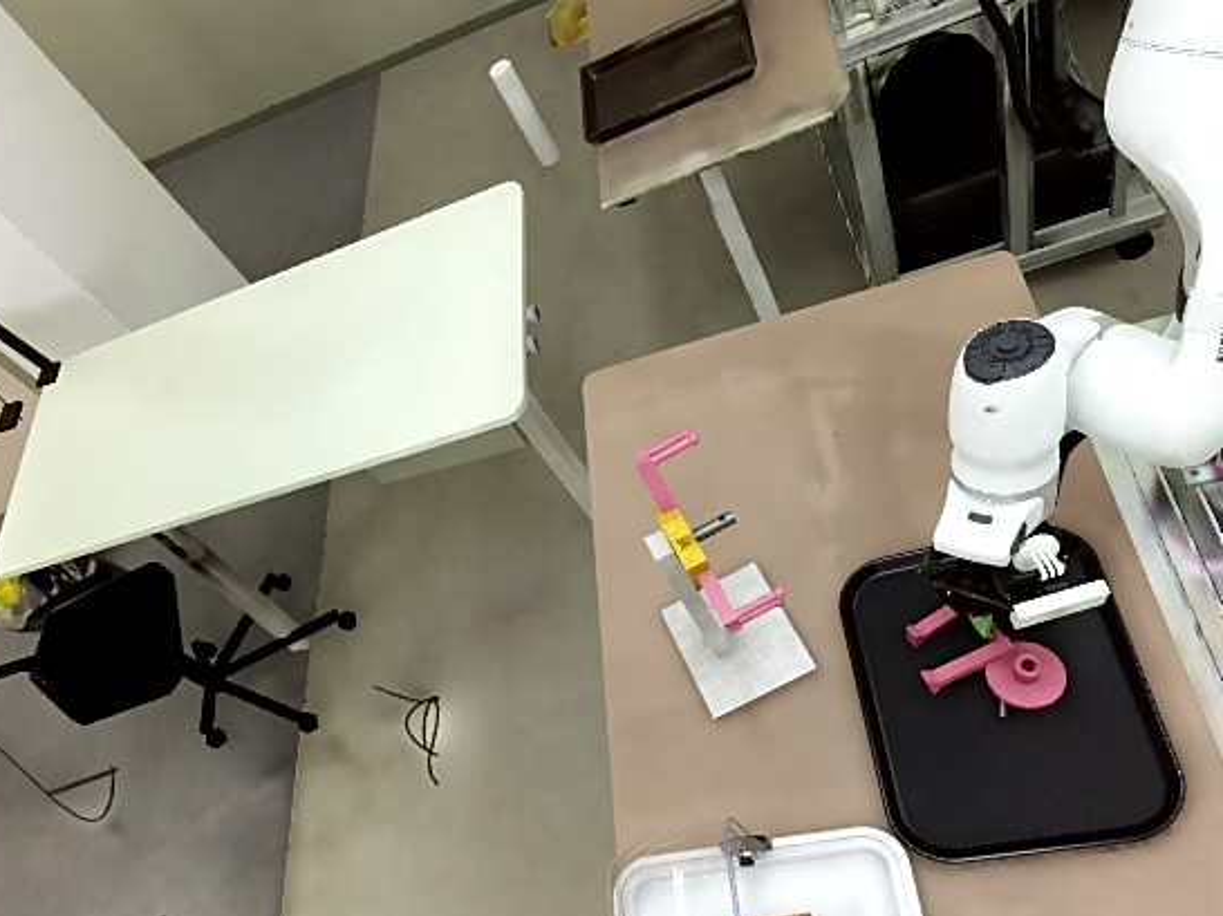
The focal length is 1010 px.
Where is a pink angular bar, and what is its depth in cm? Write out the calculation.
Pixel: (1000, 650)
Opposite edges: (930, 689), (1004, 636)
Span in pixels = √((1004 − 930)² + (689 − 636)²) = 91 px
Actual span ≈ 9.4 cm
Distance from the camera = focal length × actual span ÷ span in pixels = 1010 × 9.4 ÷ 91 = 104.3 cm
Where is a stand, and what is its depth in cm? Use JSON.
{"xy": [715, 661], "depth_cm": 119.5}
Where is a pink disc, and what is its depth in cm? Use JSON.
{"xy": [1022, 690], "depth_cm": 103.0}
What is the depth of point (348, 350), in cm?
177.8
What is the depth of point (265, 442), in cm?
174.9
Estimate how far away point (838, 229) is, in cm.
263.4
